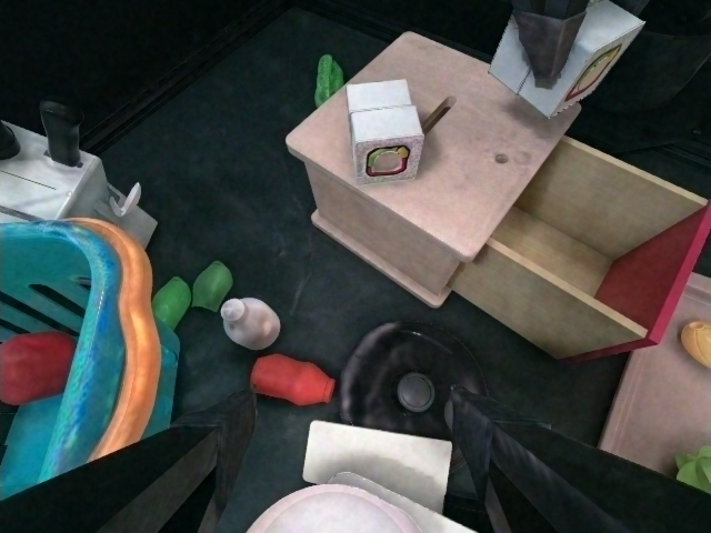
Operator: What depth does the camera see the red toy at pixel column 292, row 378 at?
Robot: 23 cm.
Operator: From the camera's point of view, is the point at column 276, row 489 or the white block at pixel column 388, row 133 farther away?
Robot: The point at column 276, row 489.
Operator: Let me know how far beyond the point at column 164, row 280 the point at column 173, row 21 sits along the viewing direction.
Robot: 8 cm.
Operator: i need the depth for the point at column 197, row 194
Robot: 34 cm.
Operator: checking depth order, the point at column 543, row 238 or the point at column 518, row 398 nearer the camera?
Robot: The point at column 518, row 398.
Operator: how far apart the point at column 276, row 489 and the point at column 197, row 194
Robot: 28 cm.
